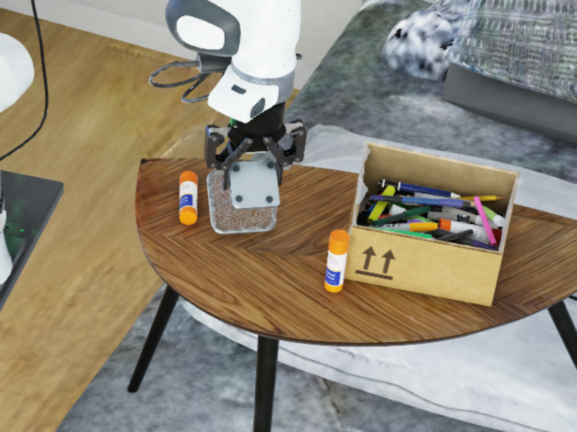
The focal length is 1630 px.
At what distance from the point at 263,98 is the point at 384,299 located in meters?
0.366

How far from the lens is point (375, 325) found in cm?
231.1

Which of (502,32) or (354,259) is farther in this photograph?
(502,32)

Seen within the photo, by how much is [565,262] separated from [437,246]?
252 millimetres

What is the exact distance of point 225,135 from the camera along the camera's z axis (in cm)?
228.4

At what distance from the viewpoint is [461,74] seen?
3547 mm

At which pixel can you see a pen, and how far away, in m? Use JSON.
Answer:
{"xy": [383, 184], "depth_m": 2.478}

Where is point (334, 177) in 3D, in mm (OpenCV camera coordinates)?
(73, -60, 2564)

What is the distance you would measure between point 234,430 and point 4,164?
1.570m

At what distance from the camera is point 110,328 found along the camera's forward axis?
374.3 cm

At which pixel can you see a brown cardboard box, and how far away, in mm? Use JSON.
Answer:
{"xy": [445, 269], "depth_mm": 2330}

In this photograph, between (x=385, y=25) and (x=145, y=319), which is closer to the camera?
(x=145, y=319)

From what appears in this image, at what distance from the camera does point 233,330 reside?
9.390 feet

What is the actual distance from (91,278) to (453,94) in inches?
38.66

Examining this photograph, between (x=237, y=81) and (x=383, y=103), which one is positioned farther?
(x=383, y=103)

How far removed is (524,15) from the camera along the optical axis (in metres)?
3.417

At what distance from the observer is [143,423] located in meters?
2.831

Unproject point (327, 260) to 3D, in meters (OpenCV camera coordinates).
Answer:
(0.056, 0.064, 2.332)

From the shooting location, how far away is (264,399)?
238.8cm
